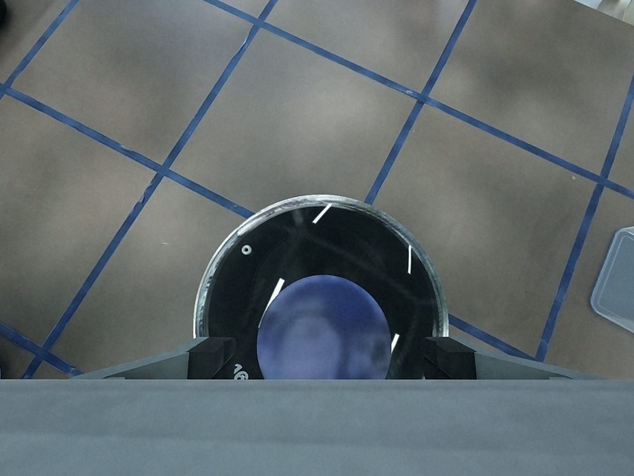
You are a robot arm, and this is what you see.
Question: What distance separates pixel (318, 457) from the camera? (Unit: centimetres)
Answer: Somewhere near 1.9 centimetres.

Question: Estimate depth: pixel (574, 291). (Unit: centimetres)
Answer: The depth is 22.5 centimetres.

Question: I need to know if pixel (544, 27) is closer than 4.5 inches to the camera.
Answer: No

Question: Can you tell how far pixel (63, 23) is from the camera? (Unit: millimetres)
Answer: Its depth is about 265 millimetres.

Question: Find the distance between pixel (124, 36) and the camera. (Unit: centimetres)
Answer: About 26.4 centimetres.

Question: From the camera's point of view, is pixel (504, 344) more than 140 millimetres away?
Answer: Yes

